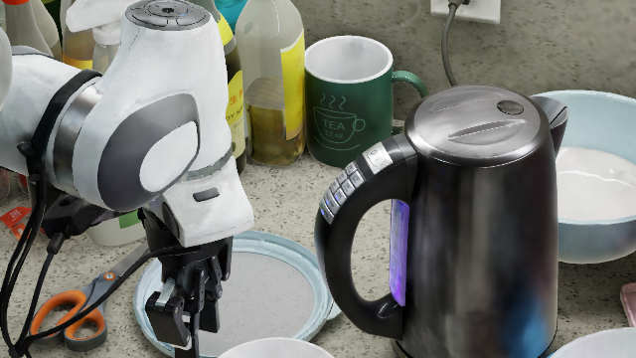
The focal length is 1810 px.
Where along the depth axis is the bottle seen at <263, 43>, counting from the camera? Report lengths in m. Answer in JSON.
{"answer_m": 1.79}
Camera distance of the electric kettle seen at <449, 183>? Report lengths in m. Answer in JSON.
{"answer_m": 1.49}
If I'm looking through this camera, how far away is the spot at pixel <219, 267>? Report lengths in m. Answer in JSON.
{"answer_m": 1.61}
The spot at pixel <299, 11> is how far from the camera? Report lengths in m. Answer in JSON.
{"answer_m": 1.91}
Tell me how far into the scene the spot at pixel <34, 174> sits, measured from the camera. Report lengths in m. Answer in JSON.
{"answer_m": 1.40}
What distance is the spot at pixel <22, 344> from the camera at? Report lengths in m. Answer in JSON.
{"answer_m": 1.54}
is the spot at pixel <157, 219> further away than 3 m from cam
Answer in JSON.
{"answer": false}
Estimate the camera's range to the spot at pixel <5, 133>. Report lengths in m. Answer in JSON.
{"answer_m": 1.42}
